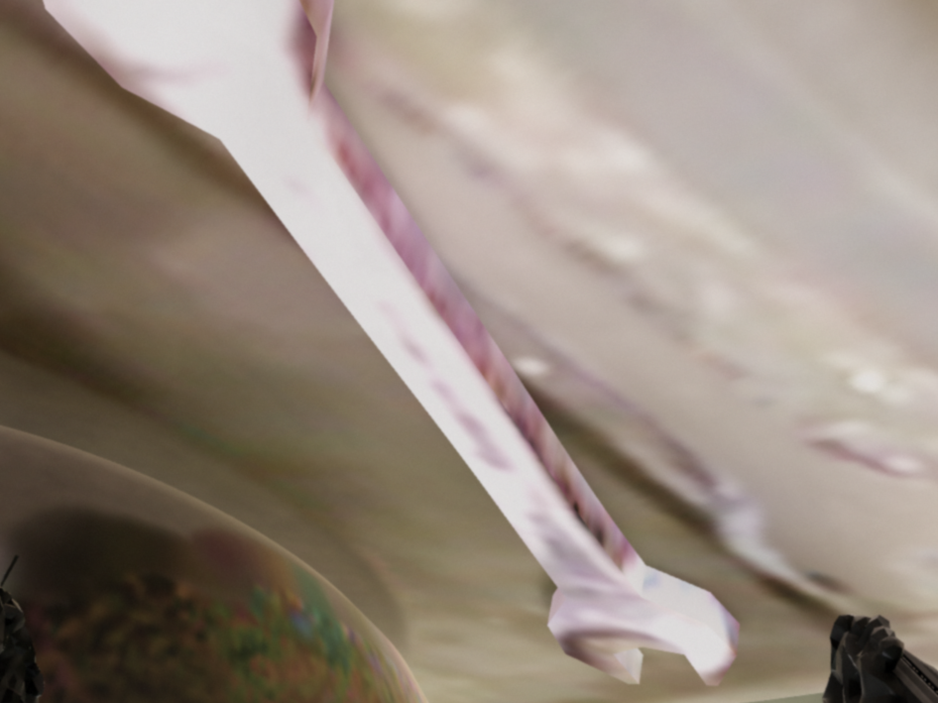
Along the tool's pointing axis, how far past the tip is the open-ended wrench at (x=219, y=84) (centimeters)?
Approx. 4.1 centimeters
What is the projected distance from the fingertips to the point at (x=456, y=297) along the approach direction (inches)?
Approx. 2.2 inches
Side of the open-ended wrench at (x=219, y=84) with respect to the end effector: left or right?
Left
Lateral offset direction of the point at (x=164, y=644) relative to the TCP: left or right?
Left
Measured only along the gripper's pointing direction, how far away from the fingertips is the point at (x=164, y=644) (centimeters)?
Approx. 4.1 centimeters
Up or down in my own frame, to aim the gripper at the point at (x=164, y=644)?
Down
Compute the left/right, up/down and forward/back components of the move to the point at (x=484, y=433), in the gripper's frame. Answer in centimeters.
0.4 centimeters right, then 1.7 centimeters down, then 6.0 centimeters forward
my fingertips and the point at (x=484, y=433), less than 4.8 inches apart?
Yep
